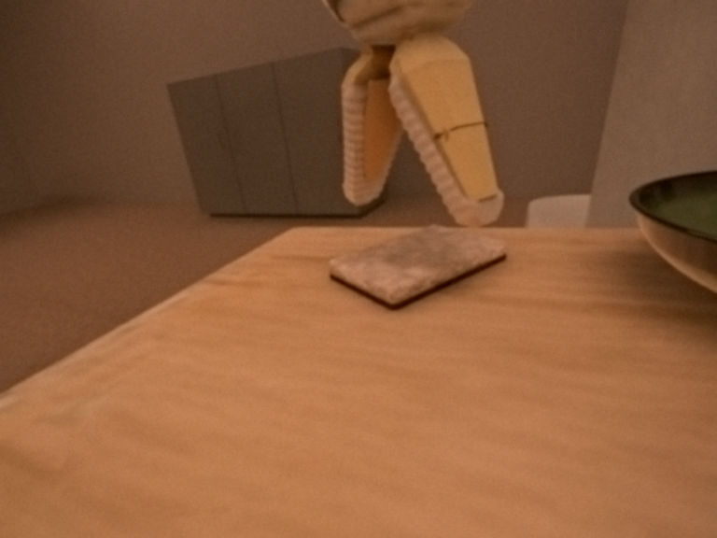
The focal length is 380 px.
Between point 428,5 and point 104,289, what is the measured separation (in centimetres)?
175.4

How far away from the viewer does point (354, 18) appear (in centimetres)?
19.6

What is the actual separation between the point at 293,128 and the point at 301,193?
1.157 feet

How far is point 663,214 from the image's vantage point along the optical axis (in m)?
0.233

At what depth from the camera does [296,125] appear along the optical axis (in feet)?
6.603

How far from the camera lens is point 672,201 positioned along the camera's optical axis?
241mm

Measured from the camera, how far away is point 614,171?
53.1cm

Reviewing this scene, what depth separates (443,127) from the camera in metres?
0.182

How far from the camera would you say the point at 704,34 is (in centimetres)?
41.7

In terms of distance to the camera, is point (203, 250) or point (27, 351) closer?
point (27, 351)

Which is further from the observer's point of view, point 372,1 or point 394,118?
point 394,118

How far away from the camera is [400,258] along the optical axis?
24.7cm

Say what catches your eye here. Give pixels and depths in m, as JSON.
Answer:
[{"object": "flat rectangular slab", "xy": [415, 268], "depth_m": 0.229}]

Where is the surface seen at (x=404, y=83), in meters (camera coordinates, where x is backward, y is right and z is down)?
(-0.184, 0.022, -0.090)

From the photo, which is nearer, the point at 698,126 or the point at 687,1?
the point at 687,1

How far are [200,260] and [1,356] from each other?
780 millimetres

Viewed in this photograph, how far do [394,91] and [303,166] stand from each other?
6.526ft

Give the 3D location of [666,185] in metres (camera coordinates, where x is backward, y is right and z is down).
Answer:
(-0.241, 0.197, -0.053)
